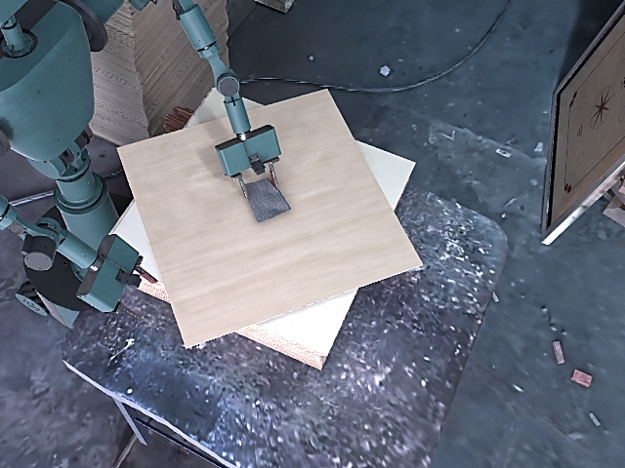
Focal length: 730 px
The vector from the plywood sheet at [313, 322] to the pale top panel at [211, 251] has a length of 0.32 meters.
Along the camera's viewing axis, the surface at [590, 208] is 3.06 meters out.
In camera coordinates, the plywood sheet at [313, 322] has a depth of 1.74 meters.
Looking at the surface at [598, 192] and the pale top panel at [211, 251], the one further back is the surface at [598, 192].
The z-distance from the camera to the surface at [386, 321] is 1.84 meters.
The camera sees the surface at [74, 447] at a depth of 2.48 meters.
